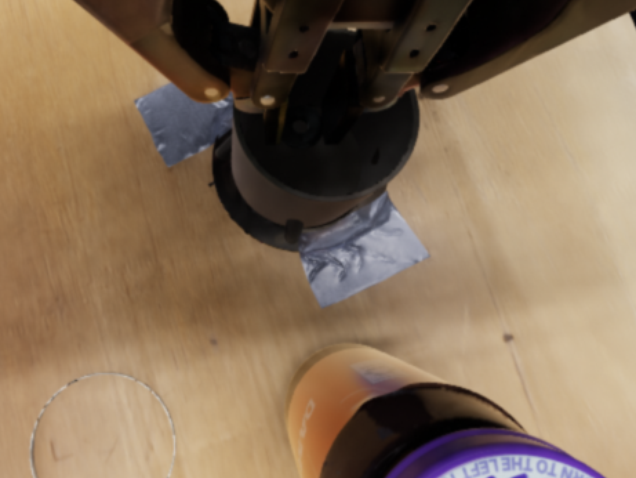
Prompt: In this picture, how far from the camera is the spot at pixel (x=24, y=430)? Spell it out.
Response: Seventeen centimetres

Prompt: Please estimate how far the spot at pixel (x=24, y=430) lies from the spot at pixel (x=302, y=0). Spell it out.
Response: Twenty-four centimetres

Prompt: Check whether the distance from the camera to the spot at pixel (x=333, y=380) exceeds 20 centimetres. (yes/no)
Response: No

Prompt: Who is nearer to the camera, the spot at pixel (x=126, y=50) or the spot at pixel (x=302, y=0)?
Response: The spot at pixel (x=302, y=0)

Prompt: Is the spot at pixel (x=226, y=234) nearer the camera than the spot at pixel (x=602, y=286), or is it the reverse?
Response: The spot at pixel (x=226, y=234)

